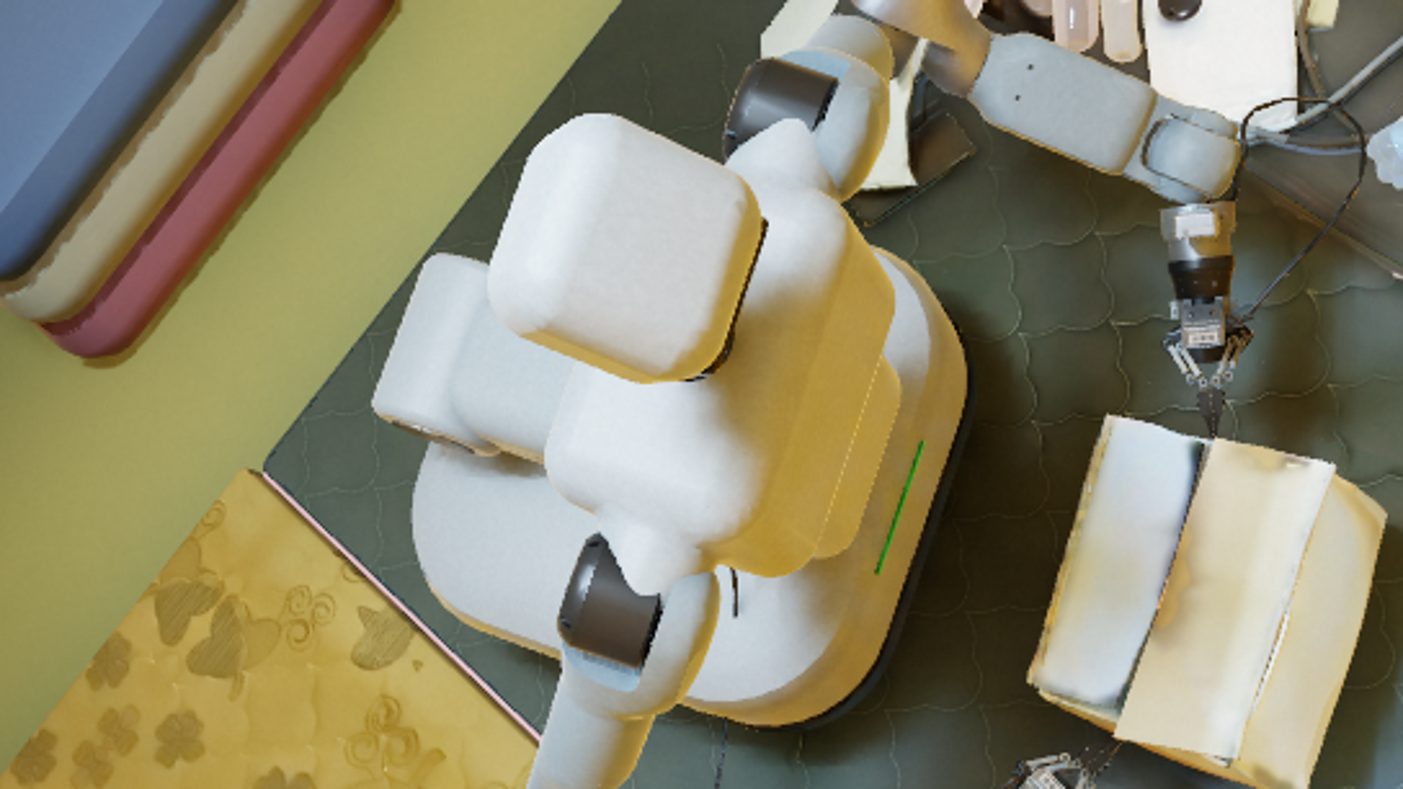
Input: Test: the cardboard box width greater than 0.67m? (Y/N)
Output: N.
